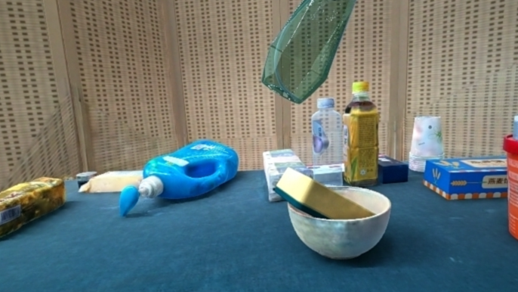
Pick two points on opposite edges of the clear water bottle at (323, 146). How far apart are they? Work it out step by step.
Real size: about 5.3 cm
Endpoints: (312, 147), (341, 146)
Apparent size = sqrt((341 - 312)^2 + (147 - 146)^2) = 29 px
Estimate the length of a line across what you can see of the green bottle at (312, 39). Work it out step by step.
Real size: about 8.2 cm
Endpoints: (287, 21), (334, 56)
Apparent size = sqrt((334 - 287)^2 + (56 - 21)^2) = 59 px
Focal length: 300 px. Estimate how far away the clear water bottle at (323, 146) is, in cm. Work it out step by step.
Distance from the camera = focal length * real size / apparent size = 300 * 5.3 / 29 = 54.8 cm
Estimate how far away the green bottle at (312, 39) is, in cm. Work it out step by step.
Distance from the camera = focal length * real size / apparent size = 300 * 8.2 / 59 = 41.7 cm
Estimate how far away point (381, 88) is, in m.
1.246
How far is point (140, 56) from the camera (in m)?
1.230
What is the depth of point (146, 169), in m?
0.549
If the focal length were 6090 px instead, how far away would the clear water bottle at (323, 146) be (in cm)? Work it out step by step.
Distance from the camera = focal length * real size / apparent size = 6090 * 5.3 / 29 = 1113.0 cm
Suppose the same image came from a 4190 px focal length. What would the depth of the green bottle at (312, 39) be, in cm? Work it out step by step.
Distance from the camera = focal length * real size / apparent size = 4190 * 8.2 / 59 = 582.3 cm
